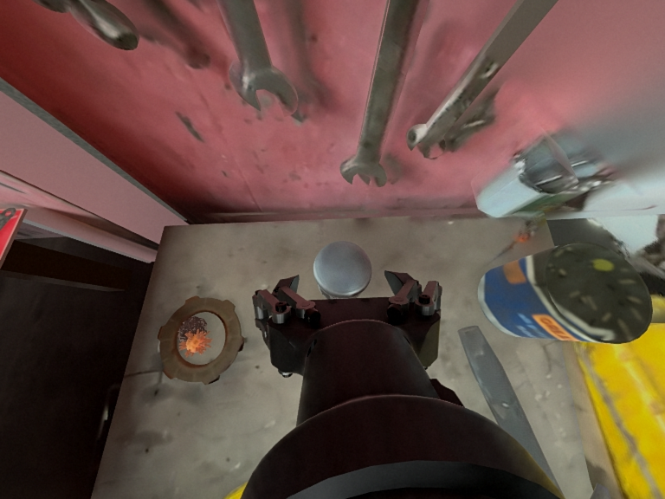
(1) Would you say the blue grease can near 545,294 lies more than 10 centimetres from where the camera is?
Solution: yep
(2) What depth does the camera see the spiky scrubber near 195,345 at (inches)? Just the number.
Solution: 9.6
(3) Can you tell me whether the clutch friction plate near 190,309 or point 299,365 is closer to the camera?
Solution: point 299,365
